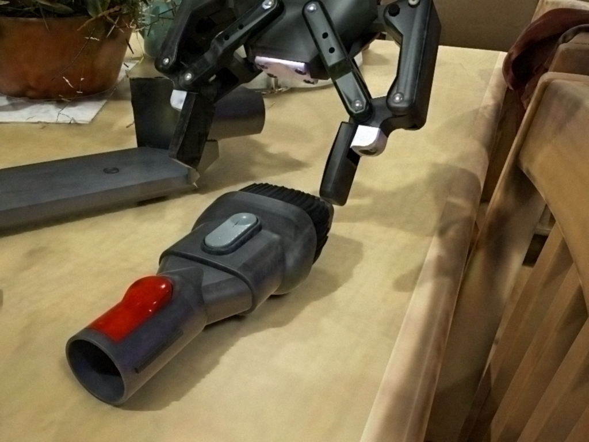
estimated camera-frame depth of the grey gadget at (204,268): 11 inches
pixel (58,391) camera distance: 10 inches
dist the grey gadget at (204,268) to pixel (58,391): 3 inches
